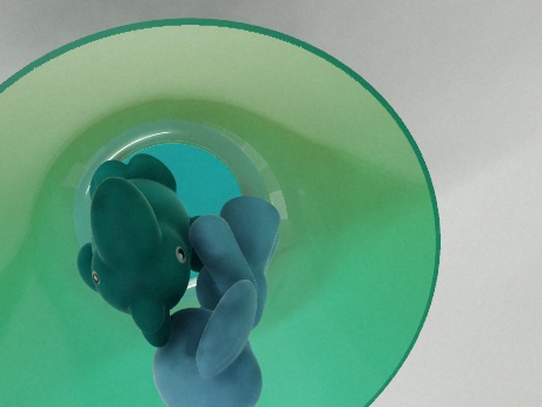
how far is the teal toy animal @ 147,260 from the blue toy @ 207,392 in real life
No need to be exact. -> 2 inches.
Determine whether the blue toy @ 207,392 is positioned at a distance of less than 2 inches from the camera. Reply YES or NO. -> NO.
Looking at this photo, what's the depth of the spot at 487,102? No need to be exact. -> 9 inches.
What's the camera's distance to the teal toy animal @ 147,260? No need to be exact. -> 5 inches.
